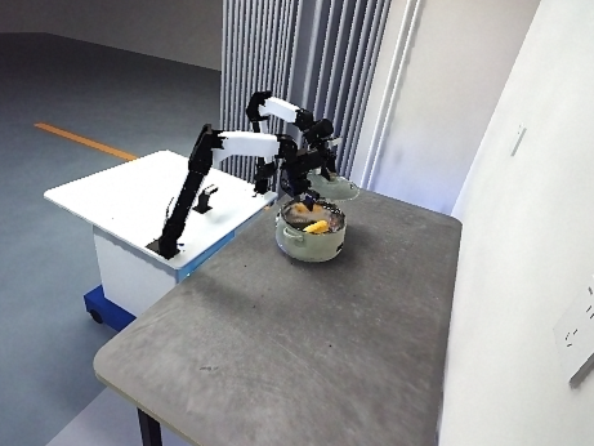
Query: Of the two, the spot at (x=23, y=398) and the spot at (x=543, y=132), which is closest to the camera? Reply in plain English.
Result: It looks like the spot at (x=543, y=132) is nearer.
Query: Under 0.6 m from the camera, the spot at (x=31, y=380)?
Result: nope
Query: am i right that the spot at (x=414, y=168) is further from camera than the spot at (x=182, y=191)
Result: yep
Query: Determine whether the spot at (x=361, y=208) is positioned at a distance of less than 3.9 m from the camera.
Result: yep
